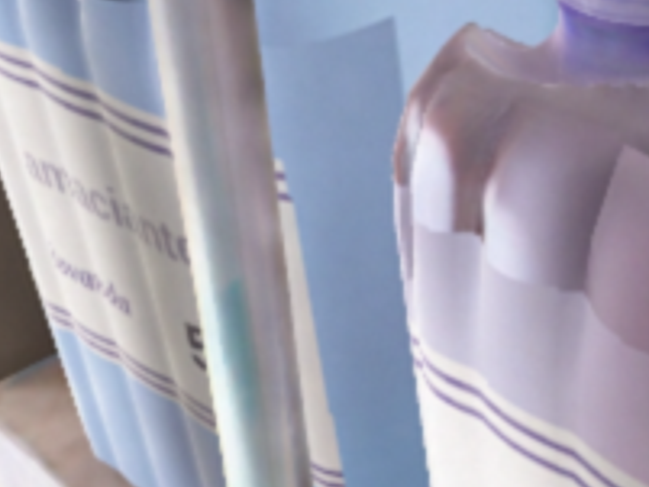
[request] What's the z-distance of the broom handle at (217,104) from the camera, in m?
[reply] Approximately 0.304 m
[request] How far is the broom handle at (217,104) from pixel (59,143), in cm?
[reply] Approximately 15.0 cm
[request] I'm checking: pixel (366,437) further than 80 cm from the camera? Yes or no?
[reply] No
